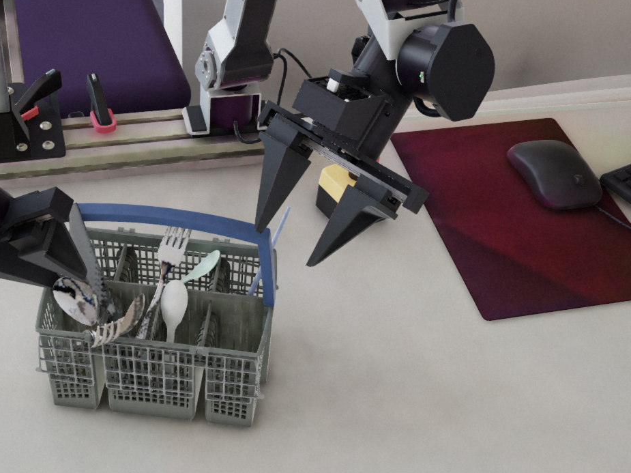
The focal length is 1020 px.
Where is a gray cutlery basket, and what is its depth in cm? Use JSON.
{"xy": [207, 331], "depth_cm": 100.7}
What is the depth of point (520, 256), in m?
1.248
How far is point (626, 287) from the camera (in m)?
1.224
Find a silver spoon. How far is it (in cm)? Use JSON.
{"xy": [87, 308], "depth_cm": 91.9}
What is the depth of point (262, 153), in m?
1.330
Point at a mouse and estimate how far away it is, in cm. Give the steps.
Location: (569, 177)
Edge pixels: (532, 191), (580, 155)
Apparent size = sqrt((580 - 532)^2 + (191 - 155)^2) = 60 px
Physical size ≈ 8.1 cm
Distance = focal length * physical size / apparent size = 1020 * 8.1 / 60 = 137.7 cm
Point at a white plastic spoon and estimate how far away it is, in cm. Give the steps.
Location: (170, 310)
Edge pixels: (174, 279), (174, 335)
Apparent size = 335 - 279 = 56 px
Physical size ≈ 5.7 cm
Distance = focal length * physical size / apparent size = 1020 * 5.7 / 56 = 103.8 cm
